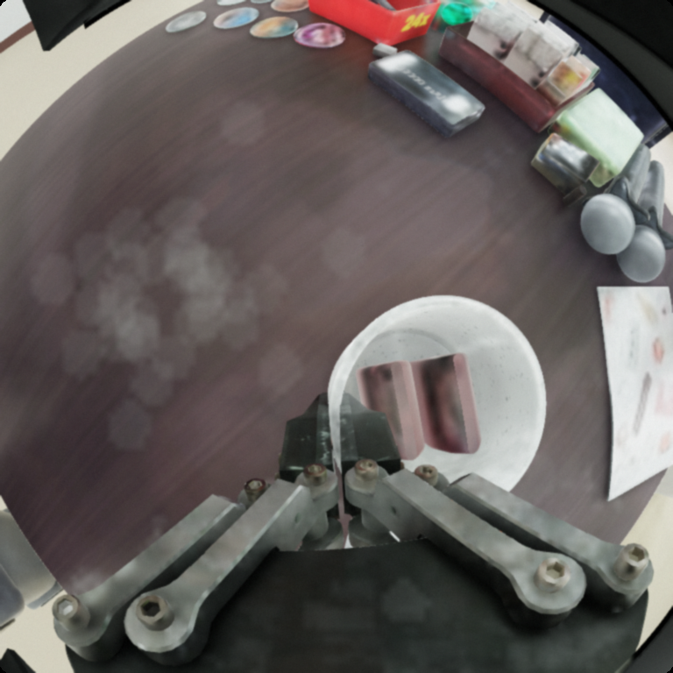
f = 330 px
Operator: How far do the fingertips need to slide left or right to match up with the small shiny box at (561, 159)? Round it.
Robot: Right: 21 cm
Operator: Suppose you drive the end effector forward by 30 cm. Would you still come up short of the dark grey box at (391, 74)? Write 1 for yes and 0 for no.
Robot: 0
Operator: Gripper needs to go left or right to reach the teal orange coaster at (273, 29)?
Robot: Left
